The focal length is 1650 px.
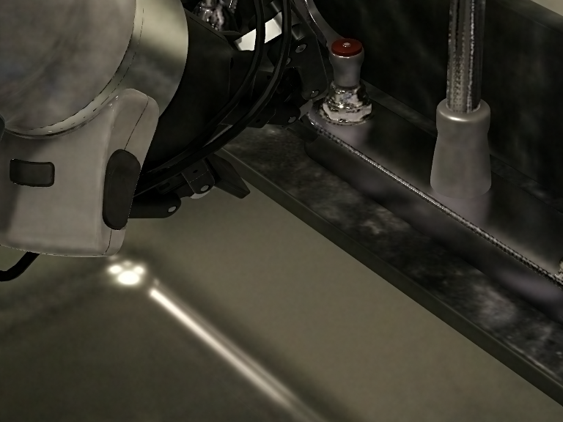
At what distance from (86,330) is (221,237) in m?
0.12

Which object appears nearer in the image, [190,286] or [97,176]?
[97,176]

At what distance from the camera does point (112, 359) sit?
1.06 meters

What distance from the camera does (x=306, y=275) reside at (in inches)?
37.95

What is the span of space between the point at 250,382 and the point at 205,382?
29 mm

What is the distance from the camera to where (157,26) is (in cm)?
65.5

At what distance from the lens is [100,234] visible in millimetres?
655

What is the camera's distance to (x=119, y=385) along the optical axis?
1.04 metres

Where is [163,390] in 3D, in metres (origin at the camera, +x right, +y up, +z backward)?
(-0.074, -0.113, -1.033)

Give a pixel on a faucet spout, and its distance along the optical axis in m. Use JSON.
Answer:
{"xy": [463, 102], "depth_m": 0.872}

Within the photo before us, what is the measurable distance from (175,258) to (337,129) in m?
0.19

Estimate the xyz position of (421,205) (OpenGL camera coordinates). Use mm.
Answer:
(77, 3, -904)

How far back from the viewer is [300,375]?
1006 mm

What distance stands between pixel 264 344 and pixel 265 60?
0.627ft

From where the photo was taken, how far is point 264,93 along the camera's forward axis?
0.74 m

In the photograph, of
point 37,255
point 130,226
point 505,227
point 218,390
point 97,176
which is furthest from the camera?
point 130,226

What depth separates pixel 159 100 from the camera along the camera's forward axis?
2.199 feet

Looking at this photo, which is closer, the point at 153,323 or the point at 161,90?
the point at 161,90
